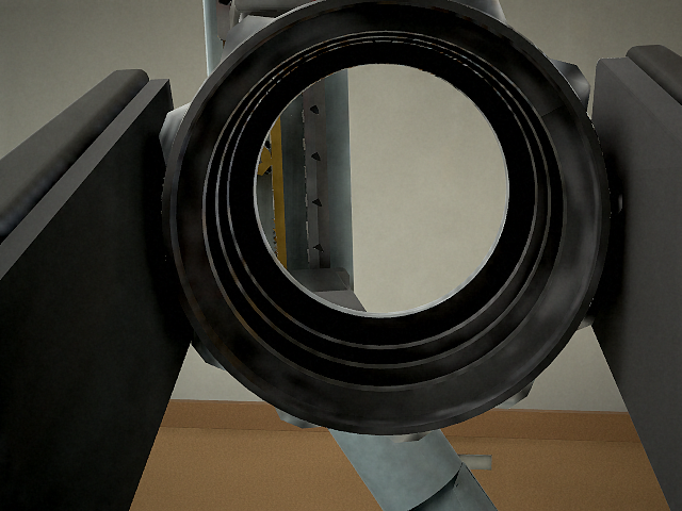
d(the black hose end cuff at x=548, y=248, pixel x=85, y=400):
4.9 cm
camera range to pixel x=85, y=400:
6.1 cm
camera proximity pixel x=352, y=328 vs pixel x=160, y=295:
pixel x=160, y=295
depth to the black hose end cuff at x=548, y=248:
8.6 cm
